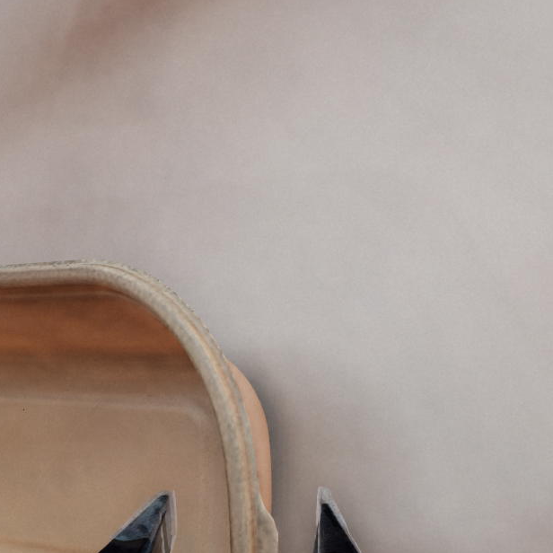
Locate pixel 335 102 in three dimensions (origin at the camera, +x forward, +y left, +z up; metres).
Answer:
(0.135, -0.018, 0.049)

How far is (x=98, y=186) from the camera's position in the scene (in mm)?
164

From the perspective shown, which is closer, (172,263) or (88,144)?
(172,263)

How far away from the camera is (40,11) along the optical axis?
0.624 feet

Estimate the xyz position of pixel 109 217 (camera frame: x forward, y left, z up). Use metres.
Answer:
(0.160, 0.055, 0.018)

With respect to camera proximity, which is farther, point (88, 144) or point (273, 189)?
point (88, 144)

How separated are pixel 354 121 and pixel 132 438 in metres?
0.115

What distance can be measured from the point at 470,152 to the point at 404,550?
105mm

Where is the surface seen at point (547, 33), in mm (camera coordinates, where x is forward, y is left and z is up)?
(115, -69, 61)

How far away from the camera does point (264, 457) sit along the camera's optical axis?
0.352ft

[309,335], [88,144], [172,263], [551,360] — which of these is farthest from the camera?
[88,144]

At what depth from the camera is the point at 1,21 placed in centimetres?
19.8

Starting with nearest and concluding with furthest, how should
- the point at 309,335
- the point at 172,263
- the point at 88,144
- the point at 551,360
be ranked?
the point at 551,360 < the point at 309,335 < the point at 172,263 < the point at 88,144

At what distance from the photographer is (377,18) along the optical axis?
0.135 m

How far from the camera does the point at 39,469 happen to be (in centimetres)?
14.9

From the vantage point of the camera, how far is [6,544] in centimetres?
15.0

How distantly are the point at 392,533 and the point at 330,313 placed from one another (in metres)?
0.060

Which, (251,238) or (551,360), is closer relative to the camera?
(551,360)

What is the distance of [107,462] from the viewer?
139mm

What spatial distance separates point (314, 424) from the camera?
0.119 m

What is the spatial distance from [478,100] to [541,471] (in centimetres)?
9.5

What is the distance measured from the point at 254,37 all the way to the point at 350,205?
64 millimetres

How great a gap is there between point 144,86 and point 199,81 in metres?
0.021
